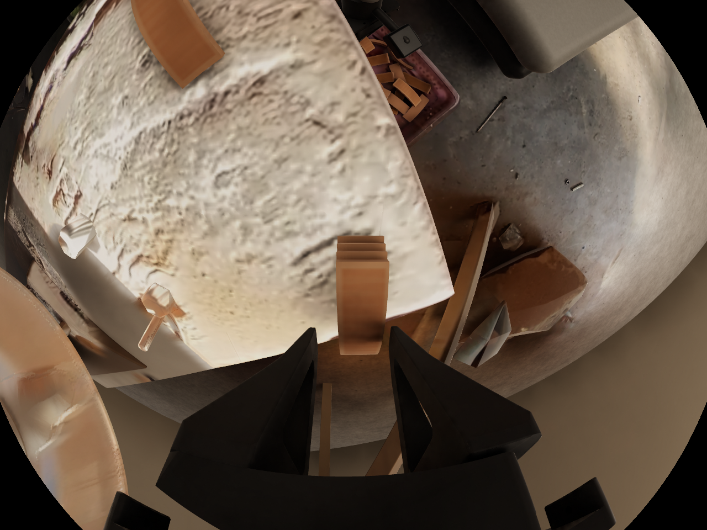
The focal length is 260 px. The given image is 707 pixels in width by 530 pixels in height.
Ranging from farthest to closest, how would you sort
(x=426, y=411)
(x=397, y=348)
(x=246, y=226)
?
(x=246, y=226) → (x=397, y=348) → (x=426, y=411)

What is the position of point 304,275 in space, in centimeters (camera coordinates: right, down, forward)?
(-2.6, 0.5, 13.8)

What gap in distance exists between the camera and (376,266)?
10.2cm

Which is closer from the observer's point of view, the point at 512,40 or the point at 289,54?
the point at 289,54

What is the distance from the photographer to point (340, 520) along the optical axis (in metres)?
0.03

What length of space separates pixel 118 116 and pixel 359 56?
0.381ft

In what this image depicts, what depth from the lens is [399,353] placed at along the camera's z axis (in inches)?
3.66

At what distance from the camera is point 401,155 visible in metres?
0.10

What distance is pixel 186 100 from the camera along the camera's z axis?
0.08m

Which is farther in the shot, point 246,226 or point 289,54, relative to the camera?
point 246,226

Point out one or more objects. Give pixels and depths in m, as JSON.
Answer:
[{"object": "small translucent chunk", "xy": [510, 236], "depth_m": 0.652}, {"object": "tall wooden stand", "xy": [454, 318], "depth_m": 0.474}]

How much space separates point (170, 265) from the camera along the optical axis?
0.13 metres

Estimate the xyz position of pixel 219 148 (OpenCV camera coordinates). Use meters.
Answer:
(-0.057, -0.050, 0.094)

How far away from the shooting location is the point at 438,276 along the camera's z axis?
0.14m

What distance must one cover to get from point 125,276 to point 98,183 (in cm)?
7.3

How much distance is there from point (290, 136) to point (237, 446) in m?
0.10

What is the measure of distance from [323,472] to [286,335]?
1055mm

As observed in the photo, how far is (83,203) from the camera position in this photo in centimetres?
9.9
